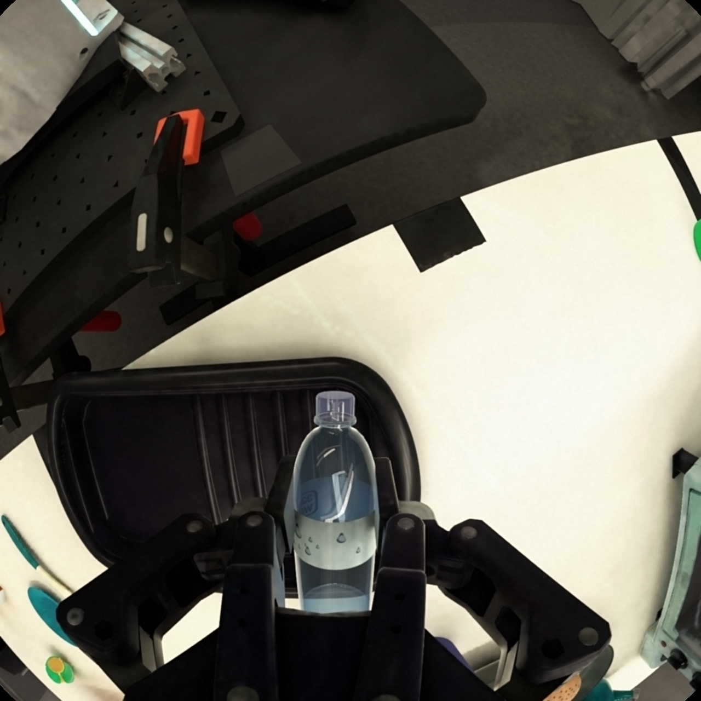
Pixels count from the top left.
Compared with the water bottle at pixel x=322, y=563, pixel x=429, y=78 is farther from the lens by 55 millimeters.
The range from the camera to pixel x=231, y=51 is 161 millimeters.
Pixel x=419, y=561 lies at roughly 74 millimeters from the camera.
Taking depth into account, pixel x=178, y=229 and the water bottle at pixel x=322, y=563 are 168 millimeters apart.
